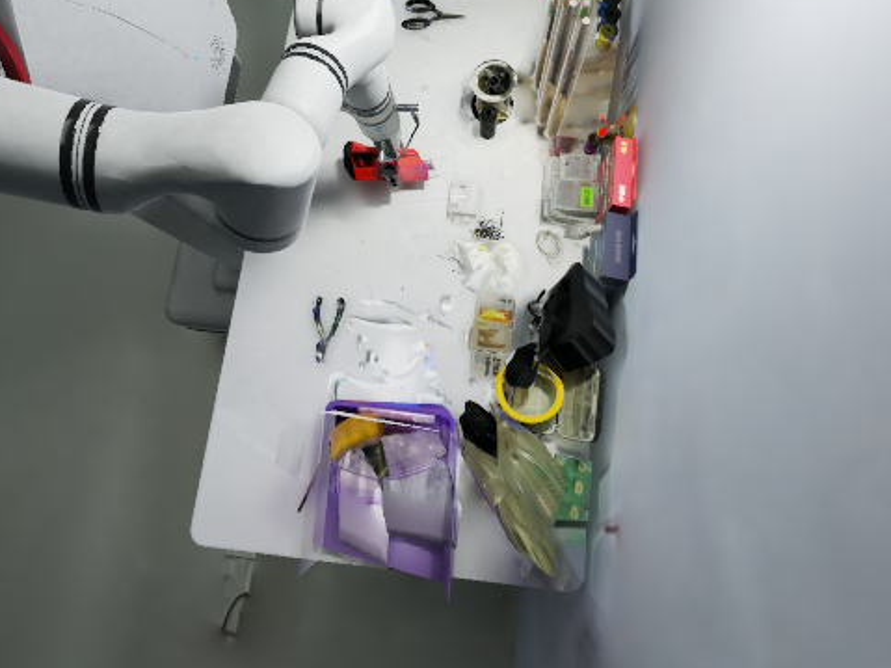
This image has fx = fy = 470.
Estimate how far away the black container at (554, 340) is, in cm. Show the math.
True span: about 18.3 cm
Endpoints: (508, 381), (606, 296)
Span in the image = sqrt((606 - 508)^2 + (381 - 296)^2) = 130 px
Depth = focal length * true span / span in the image = 470 * 18.3 / 130 = 66.2 cm
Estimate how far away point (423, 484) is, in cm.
66.5
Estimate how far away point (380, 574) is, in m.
1.383
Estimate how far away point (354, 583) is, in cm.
138.3
